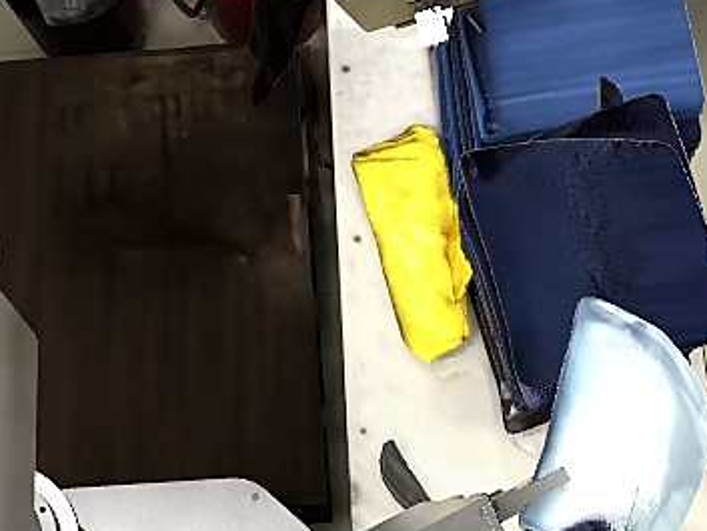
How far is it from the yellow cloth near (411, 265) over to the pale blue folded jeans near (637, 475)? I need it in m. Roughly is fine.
approximately 0.6 m
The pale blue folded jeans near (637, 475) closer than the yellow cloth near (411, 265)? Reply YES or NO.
YES
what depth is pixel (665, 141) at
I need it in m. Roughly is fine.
approximately 1.4 m
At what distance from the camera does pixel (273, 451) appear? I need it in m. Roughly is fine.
approximately 2.7 m
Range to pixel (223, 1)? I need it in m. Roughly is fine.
approximately 3.0 m
